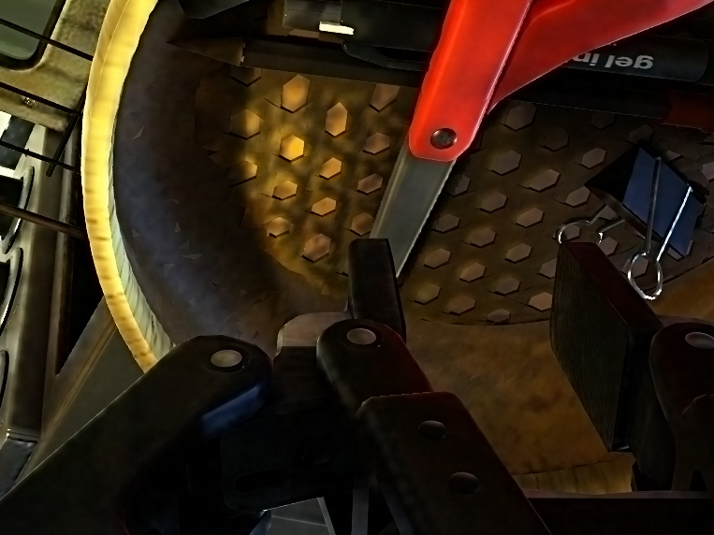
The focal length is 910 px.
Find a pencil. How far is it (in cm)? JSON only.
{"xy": [640, 103], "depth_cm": 24.0}
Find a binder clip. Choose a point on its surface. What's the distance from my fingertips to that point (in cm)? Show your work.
Where the fingertips would meet: at (466, 286), depth ≈ 17.2 cm
Binder clip: at (652, 206), depth ≈ 25.8 cm
Forward = object depth − fingertip depth = 25.8 − 17.2 = 8.6 cm
Right of the fingertips ≈ 6.8 cm
Down from the fingertips ≈ -1.4 cm
Distance = √(forward² + right² + down²) = √(8.6² + 6.8² + (-1.4)²) = 11.1 cm
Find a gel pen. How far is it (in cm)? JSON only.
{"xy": [700, 63], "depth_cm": 21.8}
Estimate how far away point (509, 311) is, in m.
0.303
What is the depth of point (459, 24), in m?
0.204
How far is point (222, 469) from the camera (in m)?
0.117
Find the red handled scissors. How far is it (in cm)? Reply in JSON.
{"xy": [569, 20], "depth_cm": 20.2}
